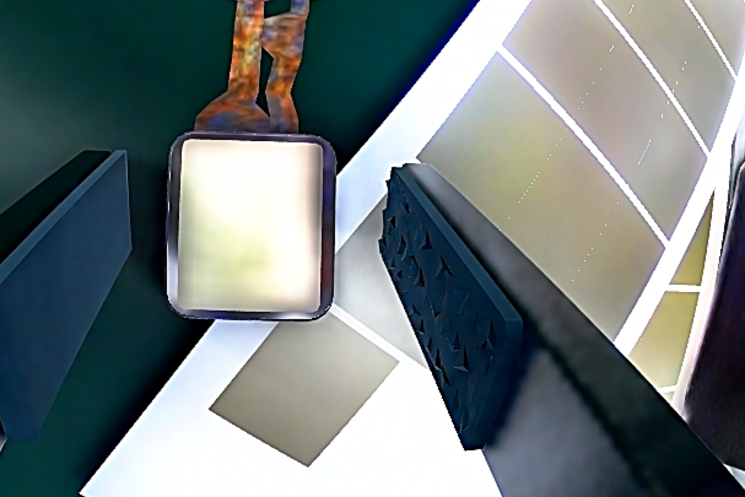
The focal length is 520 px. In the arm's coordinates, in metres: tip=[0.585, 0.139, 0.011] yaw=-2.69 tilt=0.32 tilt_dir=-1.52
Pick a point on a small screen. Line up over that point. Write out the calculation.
Small screen: pixel (246, 183)
Spot straight below the gripper: (250, 203)
Gap right in the picture ≈ 0.000 m
Gap up in the picture ≈ 0.004 m
Picture right, in the arm's axes = (cos(yaw), sin(yaw)) = (cos(-2.69), sin(-2.69)) = (-0.900, -0.436)
Picture up, in the arm's axes = (-sin(yaw), cos(yaw)) = (0.436, -0.900)
Move = gap right × picture right + gap up × picture up = 0.000 × (-0.900, -0.436) + 0.004 × (0.436, -0.900) = (0.002, -0.004) m
Target = tip + move = (0.585, 0.139) + (0.002, -0.004) = (0.587, 0.135) m
Length of the move = √(0.002² + (-0.004)²) = 0.004 m
Lined up to begin with (within 0.02 m)? 0.004 < 0.02, so yes
